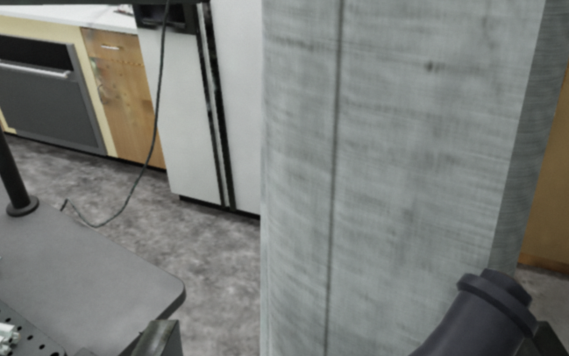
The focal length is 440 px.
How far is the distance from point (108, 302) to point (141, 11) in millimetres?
1317

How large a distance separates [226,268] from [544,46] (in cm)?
185.1

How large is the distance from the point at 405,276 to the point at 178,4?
5.530 feet

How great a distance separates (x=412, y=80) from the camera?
8.1cm

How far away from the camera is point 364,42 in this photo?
0.083 meters

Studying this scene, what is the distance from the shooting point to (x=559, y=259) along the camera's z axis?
1725 mm

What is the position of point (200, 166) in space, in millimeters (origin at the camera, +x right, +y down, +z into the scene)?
(-374, -68, 2084)

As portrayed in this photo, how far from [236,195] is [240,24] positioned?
32.89 inches

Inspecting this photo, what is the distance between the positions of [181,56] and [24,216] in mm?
1051

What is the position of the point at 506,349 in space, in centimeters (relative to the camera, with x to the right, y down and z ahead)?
(2.6, 2.0, 5.2)

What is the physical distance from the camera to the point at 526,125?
0.938ft

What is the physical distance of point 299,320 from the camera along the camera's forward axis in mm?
134

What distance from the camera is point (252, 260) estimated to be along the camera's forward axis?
6.645 ft

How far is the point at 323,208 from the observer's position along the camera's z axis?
0.109 metres

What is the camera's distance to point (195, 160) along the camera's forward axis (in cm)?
207.5

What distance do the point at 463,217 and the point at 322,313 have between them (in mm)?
53

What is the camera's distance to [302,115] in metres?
0.101

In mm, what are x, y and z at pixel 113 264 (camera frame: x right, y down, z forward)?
(-264, 129, 755)
